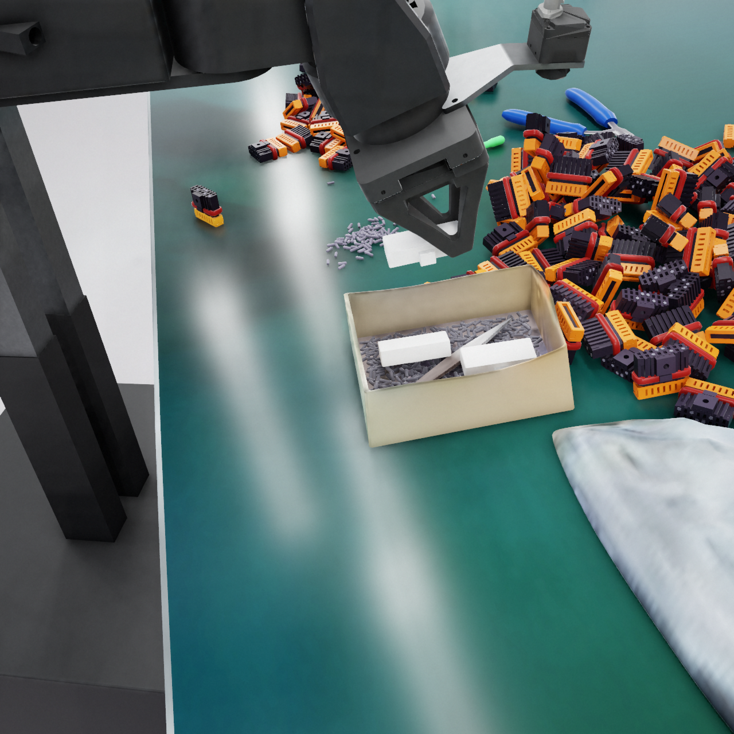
the white housing near 427,350 ↔ the spot at 140,678 distance - 752 mm
sensor-to-loose connector near 274,146 distance - 911 mm
the white housing near 427,350 depth from viewpoint - 593 mm
the spot at 45,508 depth from viewpoint - 1390 mm
the spot at 451,317 distance from viewpoint - 639 mm
